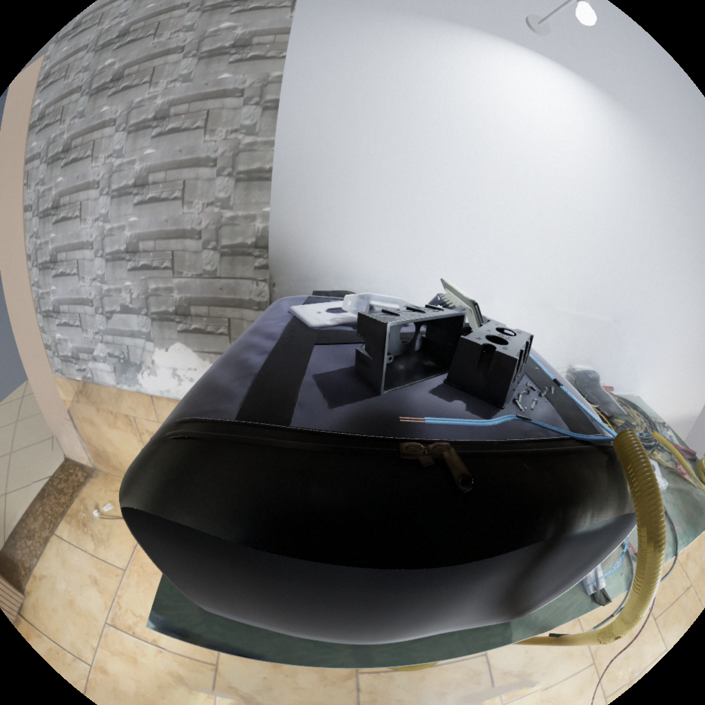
Q: From this vantage point, how far off is the yellow corrugated conduit at pixel (649, 498)? Give it in inches. Digits only.
A: 4.6
Q: Less than 20 in from the camera: is that where the white outlet cover plate at pixel (310, 316) is? Write 1 for yes and 0 for no.
A: 1
Q: Between the yellow corrugated conduit at pixel (649, 498) and the blue-purple bag at pixel (245, 471), how far is it? Give it in inches. Digits only.
A: 10.9
Q: From this vantage point, how far off is the surface at (308, 433)? Give it in inches. Digits only.
A: 7.6
Q: Camera distance of the blue-purple bag at pixel (245, 471)? Give it in inches. Digits only.
A: 6.5
Q: depth of the surface at (263, 425)
Give it in inches. Digits only.
A: 7.6
Q: Does the camera see the black outlet box at pixel (482, 373) at a greater distance than the surface at (275, 589)? Write 1 for yes and 0 for no.
A: 1
Q: Does the camera see the surface at (311, 389) from a shorter distance than the surface at (313, 451)? Write 1 for yes and 0 for no.
A: 0
